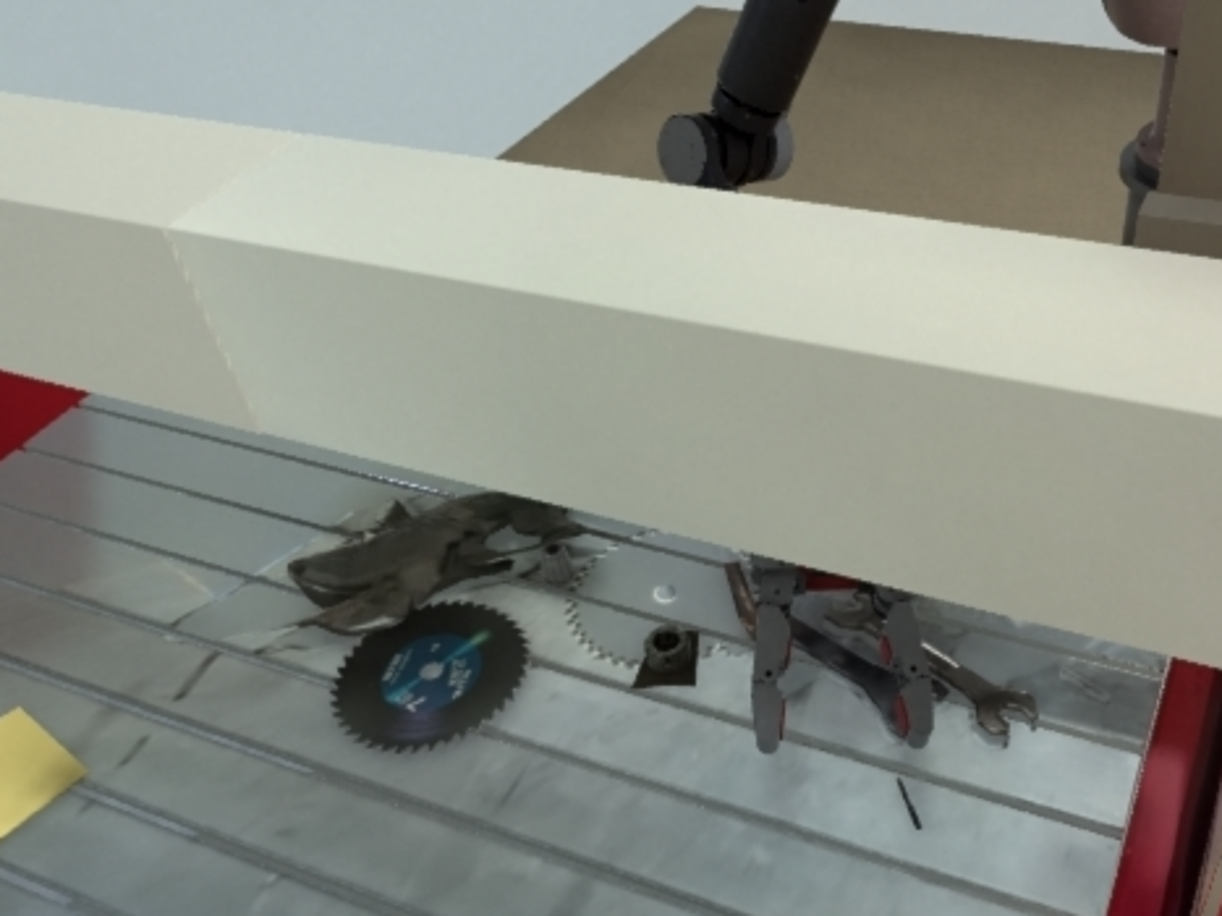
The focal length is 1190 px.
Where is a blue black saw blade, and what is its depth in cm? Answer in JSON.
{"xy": [380, 713], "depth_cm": 111.1}
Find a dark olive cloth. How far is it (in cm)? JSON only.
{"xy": [378, 590], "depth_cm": 120.3}
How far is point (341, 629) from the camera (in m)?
1.18
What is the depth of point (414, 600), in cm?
120.6
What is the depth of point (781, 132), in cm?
126.5
